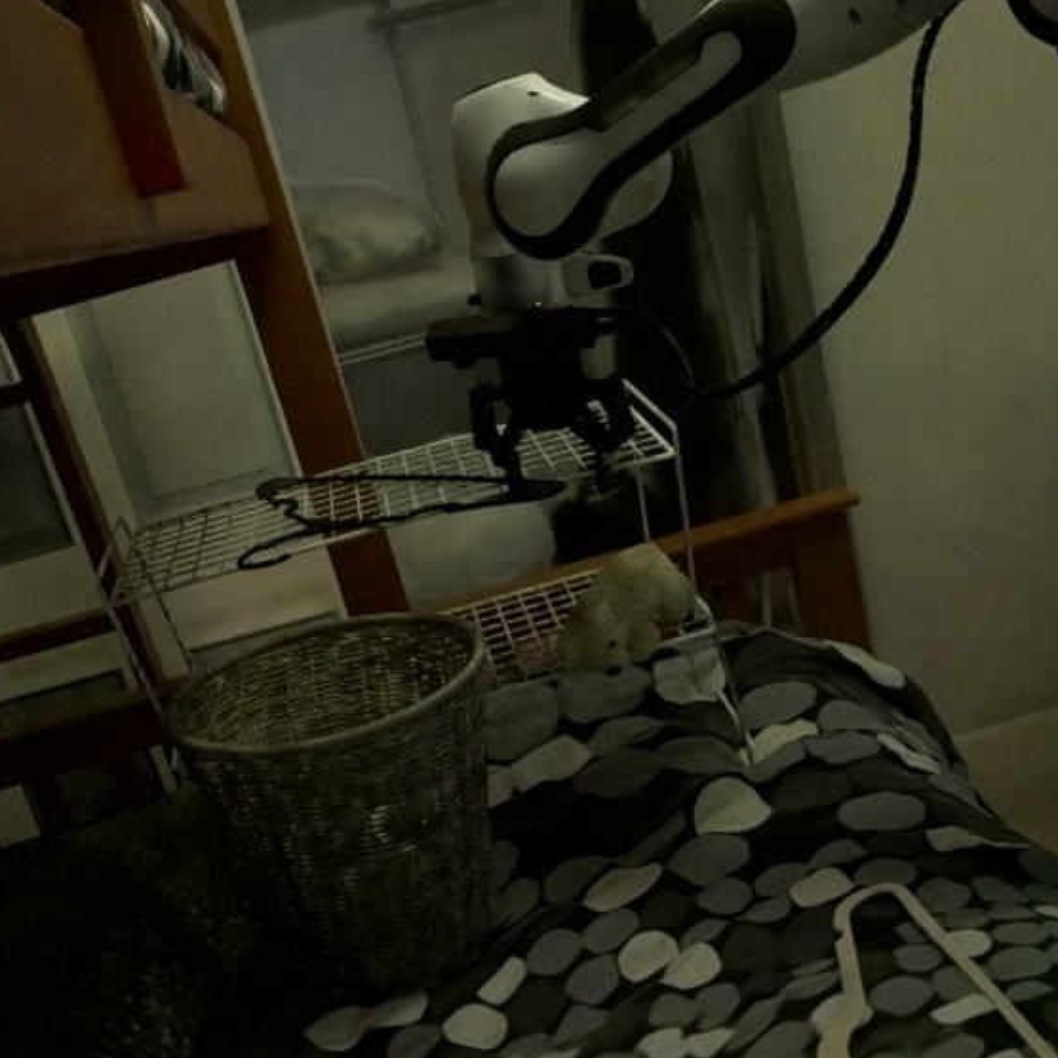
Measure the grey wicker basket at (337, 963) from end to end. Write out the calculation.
True span: about 34.4 cm
Edges: (323, 622), (332, 989)
Apparent span = sqrt((332 - 323)^2 + (989 - 622)^2) = 367 px
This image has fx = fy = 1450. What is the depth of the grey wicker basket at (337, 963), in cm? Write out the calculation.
Depth = focal length * true span / apparent span = 1450 * 34.4 / 367 = 135.9 cm
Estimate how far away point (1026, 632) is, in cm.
275.3
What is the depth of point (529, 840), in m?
1.449
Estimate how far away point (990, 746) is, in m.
2.799
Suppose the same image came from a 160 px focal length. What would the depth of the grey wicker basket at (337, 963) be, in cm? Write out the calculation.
Depth = focal length * true span / apparent span = 160 * 34.4 / 367 = 15.0 cm
